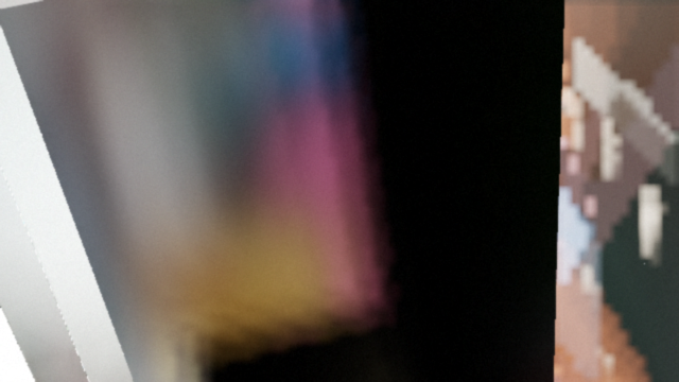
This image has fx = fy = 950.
[request] Which lies at a shorter distance from the camera: pixel [665, 107] or pixel [366, 364]?
[reply] Pixel [665, 107] is closer.
[request] camera to pixel [439, 284] distance pls
[reply] Looks like 0.710 m.
[request] What distance separates pixel [629, 376] from the camera?
[reply] 0.589 m or so.
[request] How far into the scene is pixel [74, 200], counting from the camera?
[reply] Maybe 0.602 m.
[request] Pixel [372, 167] is how far from the camera?
[reply] About 0.635 m.
